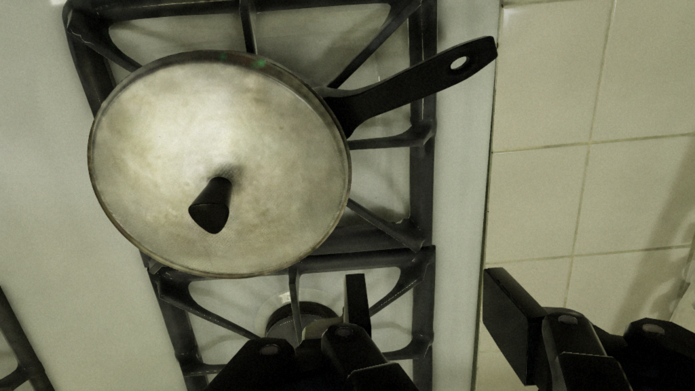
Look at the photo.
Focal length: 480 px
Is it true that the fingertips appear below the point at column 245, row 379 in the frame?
No.

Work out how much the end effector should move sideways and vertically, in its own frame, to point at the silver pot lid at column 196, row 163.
112 millimeters to the left; 25 millimeters up.

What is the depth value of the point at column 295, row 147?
280 millimeters.

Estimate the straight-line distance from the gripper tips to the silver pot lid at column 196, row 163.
169 millimeters.

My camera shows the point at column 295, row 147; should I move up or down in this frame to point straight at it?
Up.

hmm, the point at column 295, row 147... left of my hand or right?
Left.

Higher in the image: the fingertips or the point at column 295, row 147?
The point at column 295, row 147.

